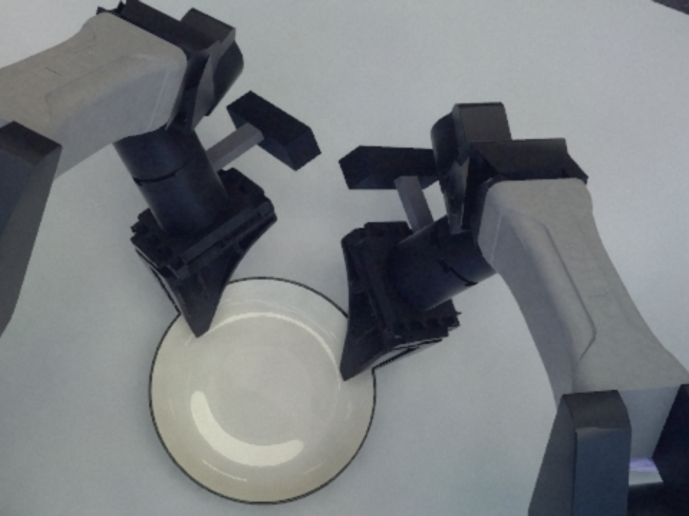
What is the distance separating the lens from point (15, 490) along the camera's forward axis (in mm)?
842

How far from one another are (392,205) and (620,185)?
0.229 metres

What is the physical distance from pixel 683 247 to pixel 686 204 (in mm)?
47

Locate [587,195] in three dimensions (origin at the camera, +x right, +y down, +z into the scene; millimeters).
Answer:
(151, -39, 657)

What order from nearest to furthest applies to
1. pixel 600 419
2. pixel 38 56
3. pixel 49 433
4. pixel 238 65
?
pixel 600 419 < pixel 38 56 < pixel 238 65 < pixel 49 433

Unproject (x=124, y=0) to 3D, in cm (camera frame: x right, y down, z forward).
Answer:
(-21.5, -25.1, 103.5)

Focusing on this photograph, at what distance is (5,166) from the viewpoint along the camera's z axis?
1.567 feet

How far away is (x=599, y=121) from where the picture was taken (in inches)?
41.49

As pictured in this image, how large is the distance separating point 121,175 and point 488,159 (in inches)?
16.05

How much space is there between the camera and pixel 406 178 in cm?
82.0

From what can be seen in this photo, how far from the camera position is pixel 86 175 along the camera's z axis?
95.7 cm

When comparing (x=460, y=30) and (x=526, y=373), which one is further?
(x=460, y=30)

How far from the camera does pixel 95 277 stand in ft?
3.019

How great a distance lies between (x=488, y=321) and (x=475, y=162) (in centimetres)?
29.1

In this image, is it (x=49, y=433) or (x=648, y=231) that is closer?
(x=49, y=433)

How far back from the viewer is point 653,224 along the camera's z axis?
1016 millimetres

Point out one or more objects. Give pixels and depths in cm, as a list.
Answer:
- white plate (253,432): 85.5 cm

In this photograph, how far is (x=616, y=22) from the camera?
3.627 ft
